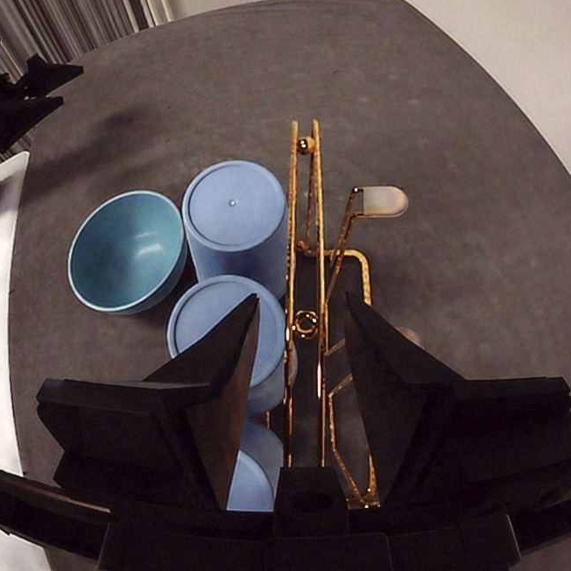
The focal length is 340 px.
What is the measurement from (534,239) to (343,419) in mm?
302

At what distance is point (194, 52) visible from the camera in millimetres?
490

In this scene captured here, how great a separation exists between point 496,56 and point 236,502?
0.678 meters

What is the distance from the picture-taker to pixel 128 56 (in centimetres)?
51.0

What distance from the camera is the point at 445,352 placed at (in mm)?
288

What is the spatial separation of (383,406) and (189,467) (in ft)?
0.166

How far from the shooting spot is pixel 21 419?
28.1 centimetres

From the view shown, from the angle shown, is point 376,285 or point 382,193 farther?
point 376,285

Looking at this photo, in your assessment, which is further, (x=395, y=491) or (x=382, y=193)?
(x=382, y=193)

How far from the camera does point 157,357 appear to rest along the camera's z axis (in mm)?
301

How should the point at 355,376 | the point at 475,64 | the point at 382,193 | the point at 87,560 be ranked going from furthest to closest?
the point at 475,64 > the point at 382,193 > the point at 355,376 > the point at 87,560

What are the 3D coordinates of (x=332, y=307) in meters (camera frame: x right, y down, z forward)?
(0.043, 0.020, 0.310)

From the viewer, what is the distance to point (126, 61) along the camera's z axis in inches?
19.78

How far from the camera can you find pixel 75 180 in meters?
0.393

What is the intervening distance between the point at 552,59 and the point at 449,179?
28.1 centimetres

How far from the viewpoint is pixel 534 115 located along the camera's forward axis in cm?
39.3

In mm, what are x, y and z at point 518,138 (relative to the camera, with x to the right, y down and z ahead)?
(336, -219, 387)
